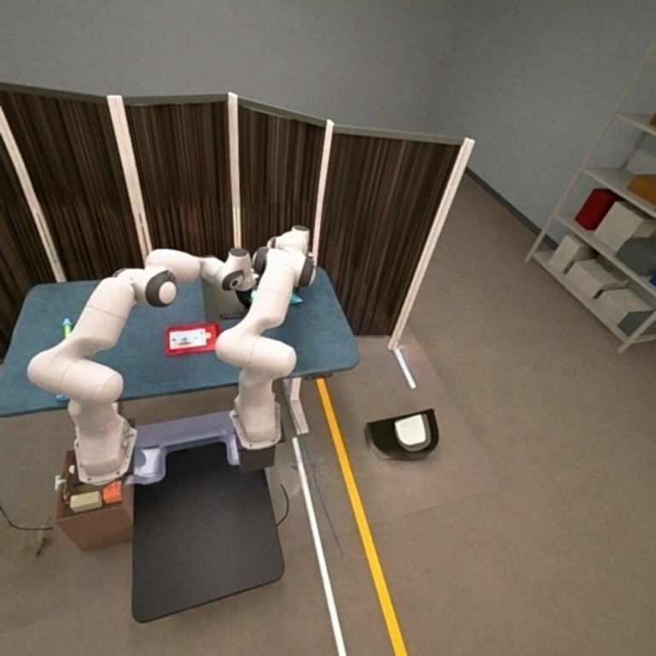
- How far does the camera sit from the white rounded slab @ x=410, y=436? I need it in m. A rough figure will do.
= 2.2
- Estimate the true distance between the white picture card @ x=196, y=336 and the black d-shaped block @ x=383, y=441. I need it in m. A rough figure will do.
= 1.1
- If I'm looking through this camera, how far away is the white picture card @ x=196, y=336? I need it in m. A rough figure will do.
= 1.7
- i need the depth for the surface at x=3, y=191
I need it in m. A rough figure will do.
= 1.8
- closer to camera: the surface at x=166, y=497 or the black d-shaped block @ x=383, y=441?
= surface at x=166, y=497
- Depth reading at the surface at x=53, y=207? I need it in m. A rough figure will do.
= 1.9
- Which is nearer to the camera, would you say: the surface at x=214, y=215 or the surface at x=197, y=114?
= surface at x=197, y=114
